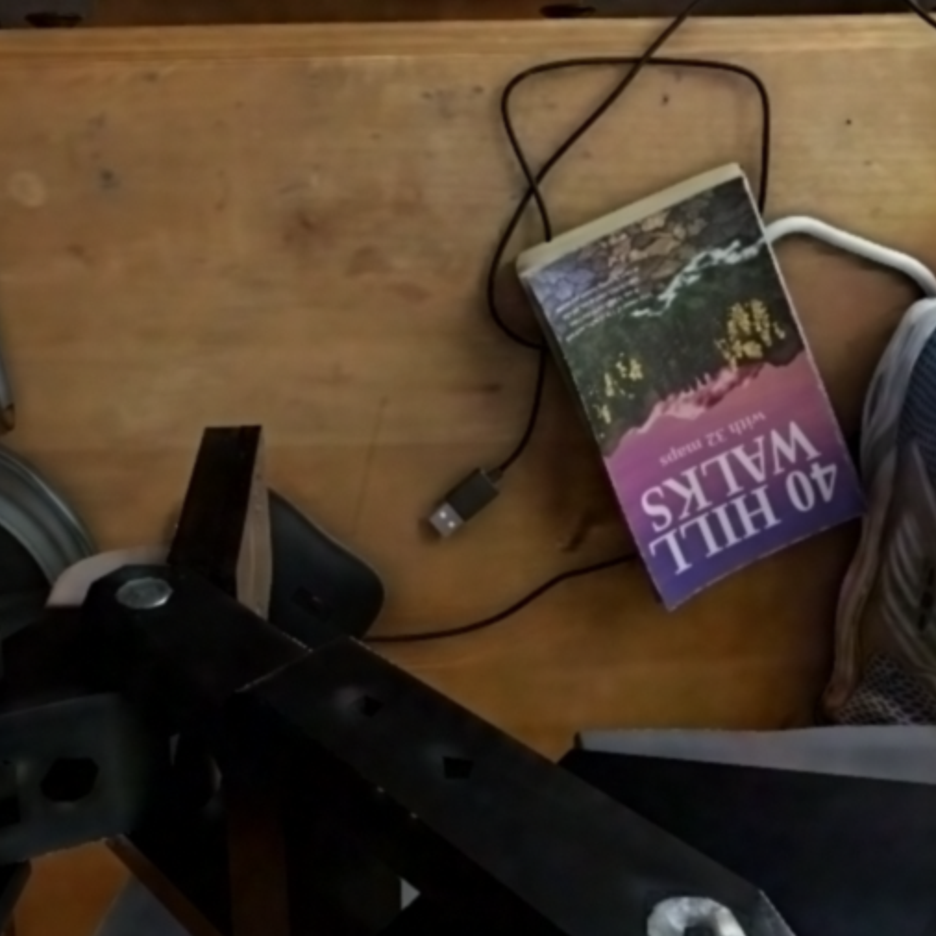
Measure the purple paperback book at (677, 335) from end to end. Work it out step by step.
Actual size: about 17.2 cm
Edge pixels: (623, 205), (769, 552)
Size in pixels = sqrt((769 - 623)^2 + (552 - 205)^2) = 376 px
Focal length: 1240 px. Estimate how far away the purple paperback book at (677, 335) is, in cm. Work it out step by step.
Depth = focal length * actual size / size in pixels = 1240 * 17.2 / 376 = 56.7 cm
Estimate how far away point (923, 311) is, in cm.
55.0
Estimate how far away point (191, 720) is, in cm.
9.8
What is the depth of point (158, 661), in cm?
10.2
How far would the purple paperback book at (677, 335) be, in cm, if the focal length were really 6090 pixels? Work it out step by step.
Depth = focal length * actual size / size in pixels = 6090 * 17.2 / 376 = 278.6 cm
